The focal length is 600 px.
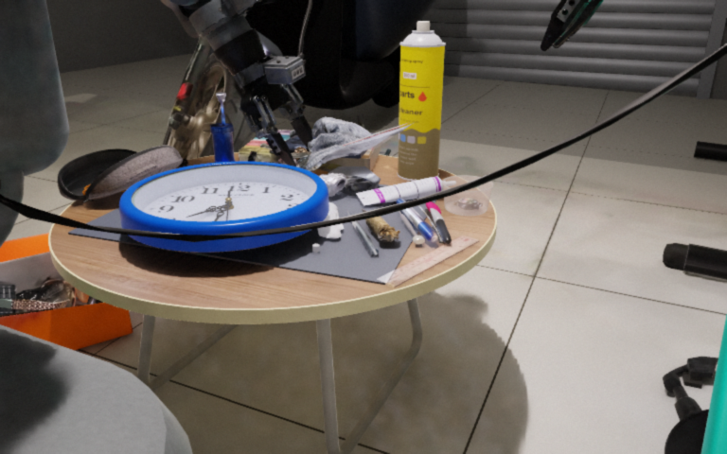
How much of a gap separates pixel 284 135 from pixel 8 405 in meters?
0.704

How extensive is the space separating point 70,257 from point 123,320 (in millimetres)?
372

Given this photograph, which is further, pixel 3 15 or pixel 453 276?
pixel 453 276

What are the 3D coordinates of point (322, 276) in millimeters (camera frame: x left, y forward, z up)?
(43, 632, -52)

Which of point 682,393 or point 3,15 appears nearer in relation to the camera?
point 3,15

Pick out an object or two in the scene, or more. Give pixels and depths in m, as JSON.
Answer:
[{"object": "yellow spray can", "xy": [411, 158], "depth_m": 0.918}, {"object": "blue cylinder", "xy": [221, 138], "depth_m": 0.977}]

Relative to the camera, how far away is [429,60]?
86.1 centimetres

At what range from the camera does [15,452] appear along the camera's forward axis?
0.402 meters

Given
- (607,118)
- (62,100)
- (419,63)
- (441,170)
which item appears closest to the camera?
(607,118)

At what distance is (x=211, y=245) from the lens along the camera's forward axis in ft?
2.041

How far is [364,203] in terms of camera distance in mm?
817

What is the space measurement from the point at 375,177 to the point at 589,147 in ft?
5.326

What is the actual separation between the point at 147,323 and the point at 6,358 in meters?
0.325

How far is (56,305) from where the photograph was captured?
1017 millimetres

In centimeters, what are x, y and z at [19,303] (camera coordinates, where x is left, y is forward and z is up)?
(56.8, 99.8, -12.6)

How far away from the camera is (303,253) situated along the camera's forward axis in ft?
2.234

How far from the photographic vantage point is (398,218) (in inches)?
30.64

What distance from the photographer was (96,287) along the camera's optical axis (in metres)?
0.610
